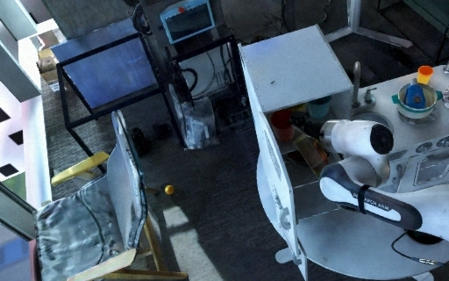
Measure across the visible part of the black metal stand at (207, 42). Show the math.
Real size ≈ 48.0 cm
Opposite edges: (170, 68), (230, 27)
Size in pixels = √((230 − 170)² + (68 − 27)²) = 73 px
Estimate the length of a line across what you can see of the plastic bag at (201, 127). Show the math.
Real size ≈ 35.7 cm
Opposite edges: (196, 101), (205, 146)
Size in pixels = √((205 − 196)² + (146 − 101)²) = 46 px
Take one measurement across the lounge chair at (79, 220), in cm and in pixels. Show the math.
Real size ≈ 84.4 cm
Opposite edges: (35, 237), (158, 191)
Size in pixels = √((158 − 35)² + (237 − 191)²) = 131 px
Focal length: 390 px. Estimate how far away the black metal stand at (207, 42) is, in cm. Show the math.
Distance = focal length × real size ÷ size in pixels = 390 × 48.0 ÷ 73 = 256.4 cm
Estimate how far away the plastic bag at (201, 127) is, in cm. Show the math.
Distance = focal length × real size ÷ size in pixels = 390 × 35.7 ÷ 46 = 302.7 cm
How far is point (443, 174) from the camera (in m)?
1.60
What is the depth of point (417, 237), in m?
1.60
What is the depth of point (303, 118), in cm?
109.5
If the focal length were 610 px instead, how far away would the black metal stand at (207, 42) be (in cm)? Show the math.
Distance = focal length × real size ÷ size in pixels = 610 × 48.0 ÷ 73 = 401.1 cm
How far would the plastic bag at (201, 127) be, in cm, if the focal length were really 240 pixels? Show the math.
Distance = focal length × real size ÷ size in pixels = 240 × 35.7 ÷ 46 = 186.3 cm
